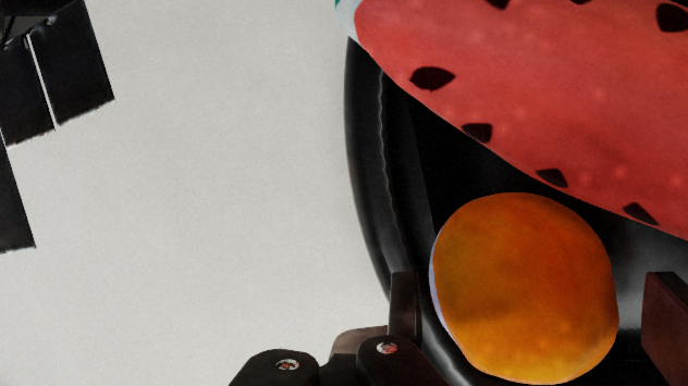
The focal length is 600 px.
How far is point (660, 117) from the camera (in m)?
0.126
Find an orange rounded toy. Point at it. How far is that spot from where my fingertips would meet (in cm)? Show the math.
Where the fingertips would meet: pixel (528, 291), depth: about 16.2 cm
Orange rounded toy: pixel (500, 310), depth: about 14.6 cm
Ahead = object depth - fingertip depth = 14.6 - 16.2 = -1.6 cm
Right of the fingertips: about -1.1 cm
Down from the fingertips: about 0.1 cm
Distance = sqrt(ahead^2 + right^2 + down^2) = sqrt((-1.6)^2 + (-1.1)^2 + 0.1^2) = 1.9 cm
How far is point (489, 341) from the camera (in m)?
0.151
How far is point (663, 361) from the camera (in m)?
0.143
